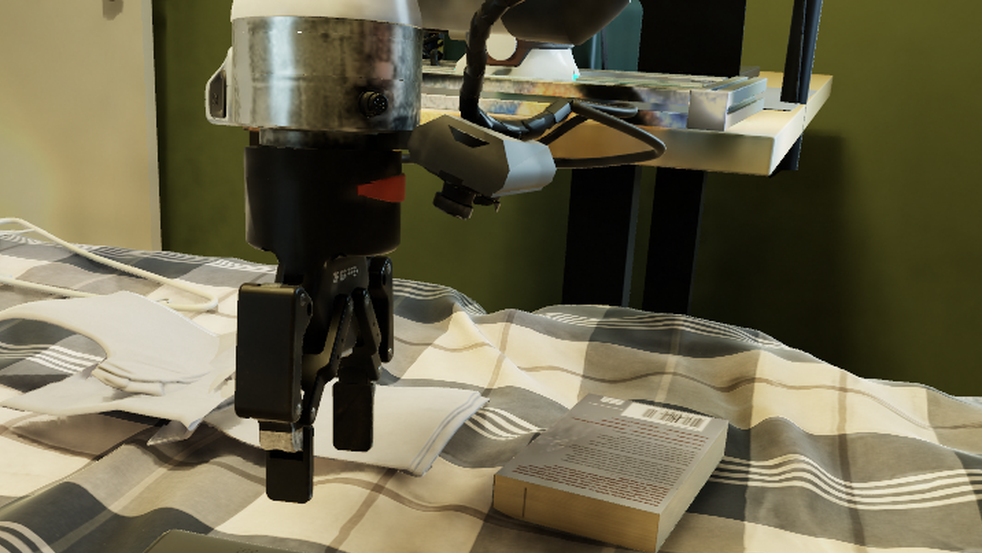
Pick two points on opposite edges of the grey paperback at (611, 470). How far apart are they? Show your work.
Real span: about 12.0 cm
Edge pixels: (518, 452), (700, 489)
Span in the image = sqrt((700 - 518)^2 + (489 - 452)^2) = 186 px
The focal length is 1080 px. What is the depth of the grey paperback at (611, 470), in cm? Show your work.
Distance from the camera = focal length * real span / span in the image = 1080 * 12.0 / 186 = 69.7 cm
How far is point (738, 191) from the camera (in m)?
2.346
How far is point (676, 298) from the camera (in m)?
2.134
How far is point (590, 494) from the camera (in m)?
0.642
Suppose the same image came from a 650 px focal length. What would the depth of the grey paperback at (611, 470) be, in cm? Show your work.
Distance from the camera = focal length * real span / span in the image = 650 * 12.0 / 186 = 41.9 cm
